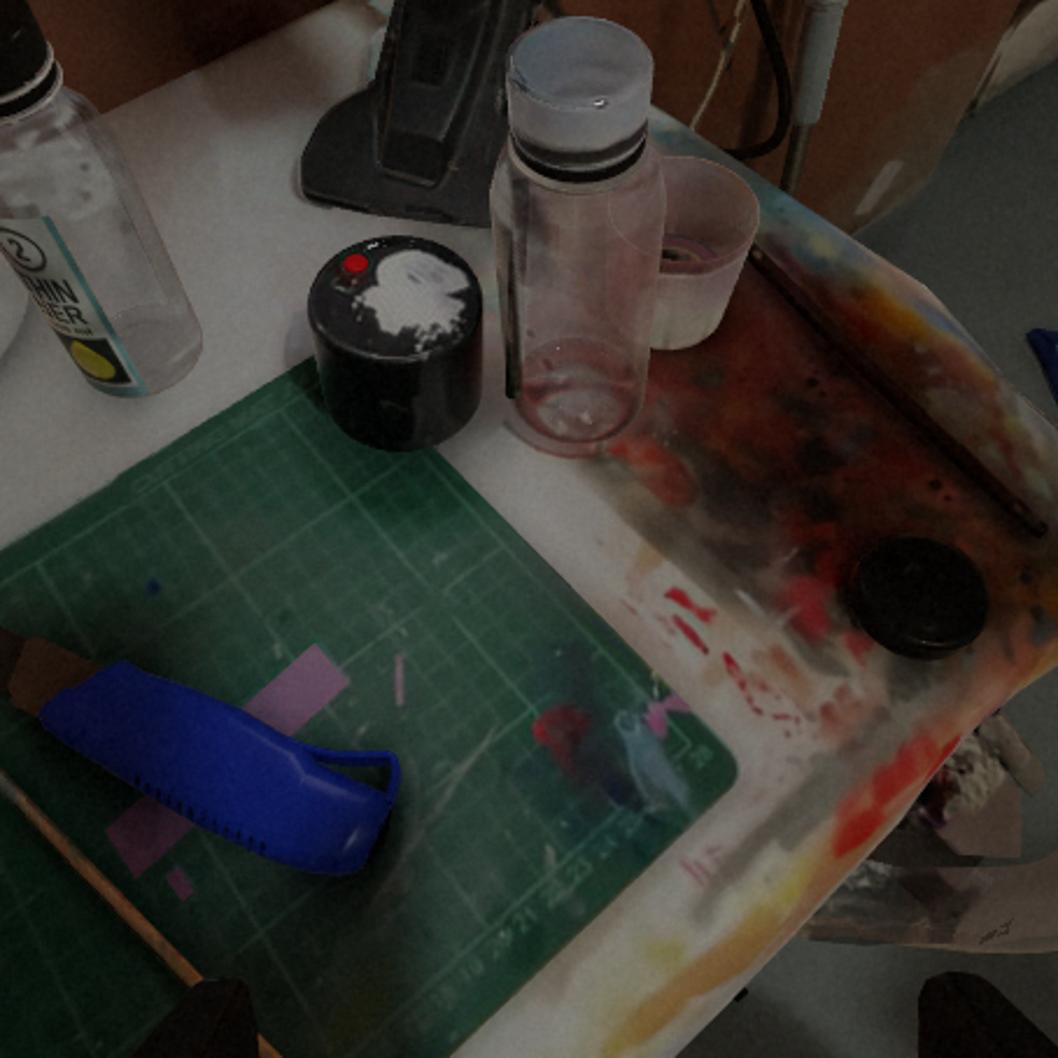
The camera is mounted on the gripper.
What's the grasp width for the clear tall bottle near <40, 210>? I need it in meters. 0.048 m
